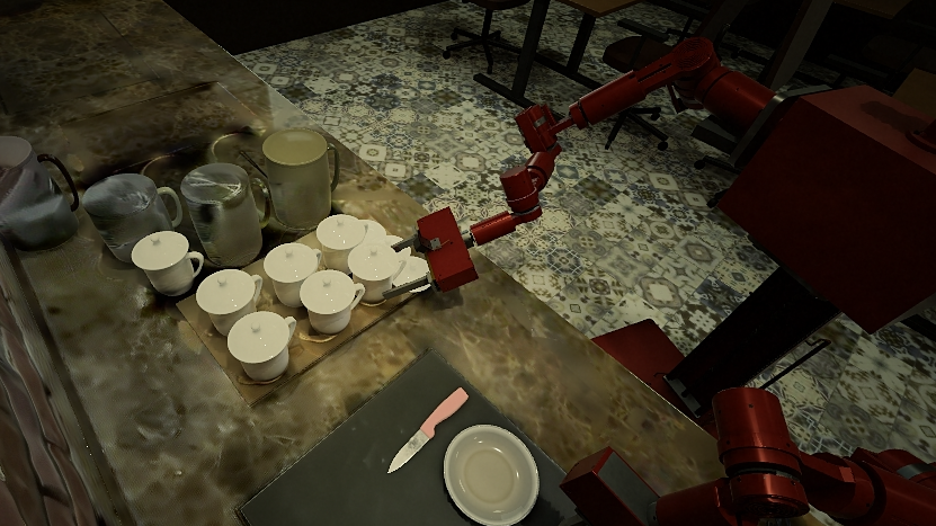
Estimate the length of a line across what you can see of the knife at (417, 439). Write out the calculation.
True size: about 18.4 cm
Edge pixels: (389, 472), (463, 390)
Apparent size = sqrt((463 - 389)^2 + (472 - 390)^2) = 110 px
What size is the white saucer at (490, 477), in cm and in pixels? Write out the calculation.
True size: about 14.6 cm
Edge pixels: (450, 496), (531, 455)
Apparent size = sqrt((531 - 450)^2 + (496 - 455)^2) = 91 px
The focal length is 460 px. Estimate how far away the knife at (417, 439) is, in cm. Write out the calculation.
Depth = focal length * true size / apparent size = 460 * 18.4 / 110 = 76.9 cm
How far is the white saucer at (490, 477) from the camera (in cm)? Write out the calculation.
Depth = focal length * true size / apparent size = 460 * 14.6 / 91 = 73.8 cm
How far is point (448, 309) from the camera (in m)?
0.939
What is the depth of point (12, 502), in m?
0.410
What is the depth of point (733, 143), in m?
0.849
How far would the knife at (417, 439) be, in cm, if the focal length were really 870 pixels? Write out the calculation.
Depth = focal length * true size / apparent size = 870 * 18.4 / 110 = 145.5 cm
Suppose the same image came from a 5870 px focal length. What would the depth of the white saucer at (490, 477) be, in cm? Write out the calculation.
Depth = focal length * true size / apparent size = 5870 * 14.6 / 91 = 941.8 cm
